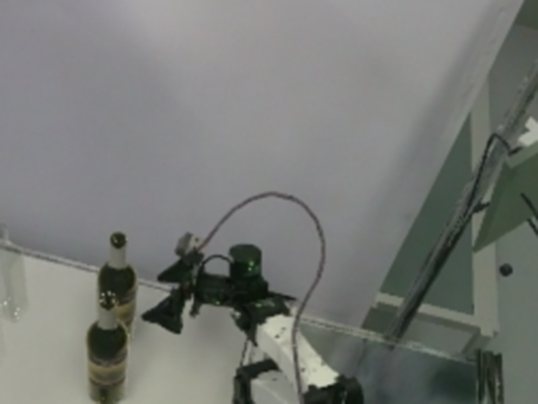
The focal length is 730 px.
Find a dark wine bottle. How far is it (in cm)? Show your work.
Position in the image: (113, 375)
Opposite edges: (85, 348), (129, 348)
Apparent span = 129 - 85 = 44 px
Physical span ≈ 7.4 cm
Distance from the camera = focal length * physical span / apparent span = 730 * 7.4 / 44 = 122.8 cm
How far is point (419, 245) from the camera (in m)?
1.798
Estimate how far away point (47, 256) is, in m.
1.600
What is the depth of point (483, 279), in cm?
176.5
